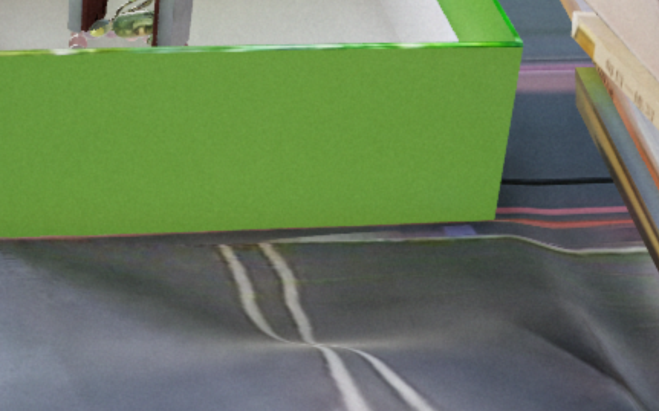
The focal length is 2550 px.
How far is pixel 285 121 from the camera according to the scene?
0.907 meters

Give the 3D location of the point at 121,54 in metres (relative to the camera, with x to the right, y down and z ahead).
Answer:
(-0.071, -0.052, 0.877)

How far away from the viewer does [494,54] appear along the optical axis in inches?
35.88

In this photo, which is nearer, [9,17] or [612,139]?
[612,139]

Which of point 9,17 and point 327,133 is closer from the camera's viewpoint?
point 327,133

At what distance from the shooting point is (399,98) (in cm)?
91.3

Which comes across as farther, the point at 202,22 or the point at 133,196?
the point at 202,22

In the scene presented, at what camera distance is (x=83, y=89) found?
2.890 feet

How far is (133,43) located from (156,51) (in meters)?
0.156

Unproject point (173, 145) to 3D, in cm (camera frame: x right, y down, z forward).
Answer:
(-5.5, -2.1, 90.1)

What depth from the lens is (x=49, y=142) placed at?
2.916 feet

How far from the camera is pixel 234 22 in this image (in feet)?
3.472

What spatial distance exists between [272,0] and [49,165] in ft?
0.694

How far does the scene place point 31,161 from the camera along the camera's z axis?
89.1cm

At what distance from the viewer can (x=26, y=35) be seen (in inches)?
40.53

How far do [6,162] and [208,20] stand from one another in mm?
190
